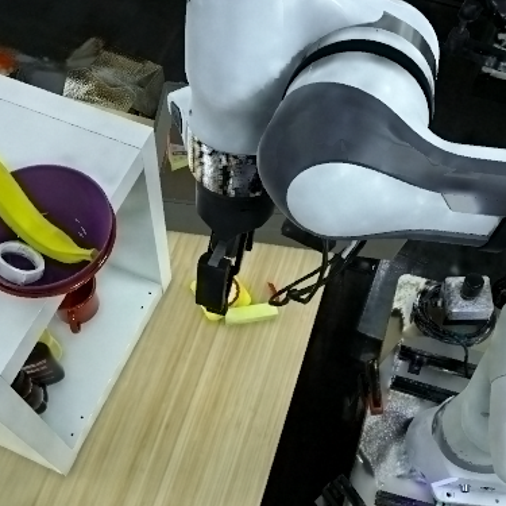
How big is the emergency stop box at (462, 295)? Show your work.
True span ≈ 9.1 cm
Opposite edges: (462, 276), (462, 325)
Span in the image = 325 - 276 = 49 px
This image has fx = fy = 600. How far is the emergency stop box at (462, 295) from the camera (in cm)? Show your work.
Distance from the camera = focal length · true span / span in the image = 600 · 9.1 / 49 = 111.4 cm
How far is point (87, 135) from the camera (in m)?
0.778
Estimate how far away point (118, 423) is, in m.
1.042
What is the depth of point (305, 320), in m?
1.123
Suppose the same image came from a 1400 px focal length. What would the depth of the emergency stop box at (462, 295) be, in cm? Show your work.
Distance from the camera = focal length · true span / span in the image = 1400 · 9.1 / 49 = 260.0 cm
